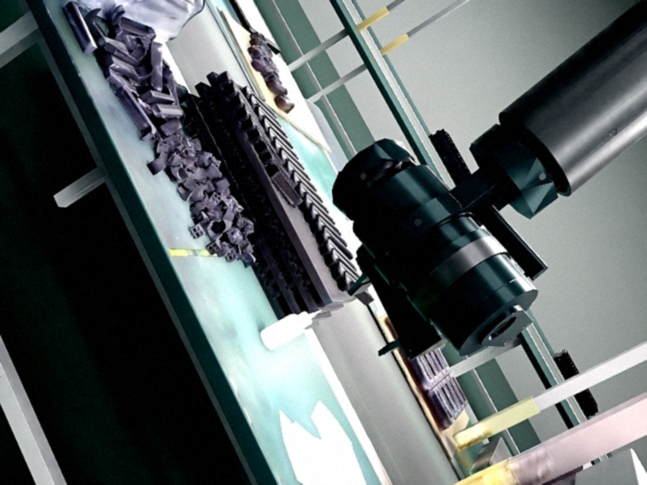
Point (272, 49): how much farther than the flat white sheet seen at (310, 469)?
approximately 1.43 meters
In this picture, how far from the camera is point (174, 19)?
approximately 1.74 meters
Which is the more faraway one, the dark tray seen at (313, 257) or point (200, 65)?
point (200, 65)
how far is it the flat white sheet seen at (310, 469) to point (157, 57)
approximately 0.76 meters
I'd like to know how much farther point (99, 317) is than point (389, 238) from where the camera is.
approximately 2.02 meters
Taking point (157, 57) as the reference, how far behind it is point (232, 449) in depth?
approximately 1.33 meters
